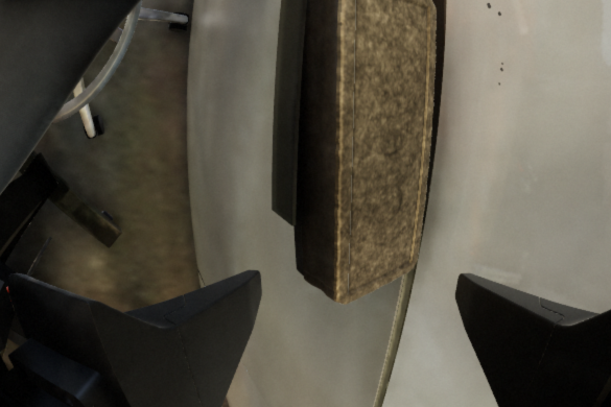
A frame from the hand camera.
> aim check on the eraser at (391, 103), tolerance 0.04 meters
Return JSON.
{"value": false}
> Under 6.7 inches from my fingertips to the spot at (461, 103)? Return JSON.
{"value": true}
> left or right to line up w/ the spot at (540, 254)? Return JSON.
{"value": "right"}
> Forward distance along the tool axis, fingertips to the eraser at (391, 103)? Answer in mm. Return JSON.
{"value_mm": 16}
